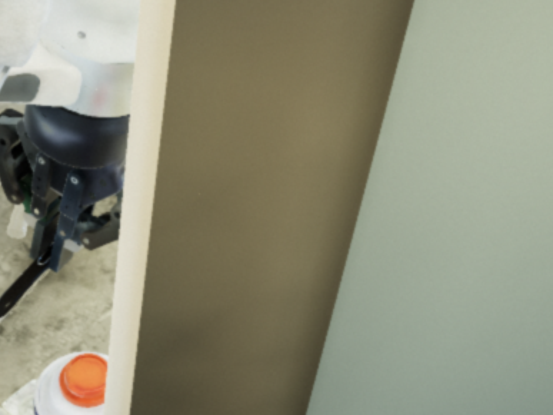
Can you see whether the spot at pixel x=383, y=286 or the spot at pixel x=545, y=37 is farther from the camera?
the spot at pixel x=383, y=286

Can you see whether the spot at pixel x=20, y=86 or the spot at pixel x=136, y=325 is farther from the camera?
the spot at pixel x=20, y=86

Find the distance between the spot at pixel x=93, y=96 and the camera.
1.23 m

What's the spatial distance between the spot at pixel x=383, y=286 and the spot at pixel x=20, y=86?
0.56 m

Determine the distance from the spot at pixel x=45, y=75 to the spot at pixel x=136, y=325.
0.59 m

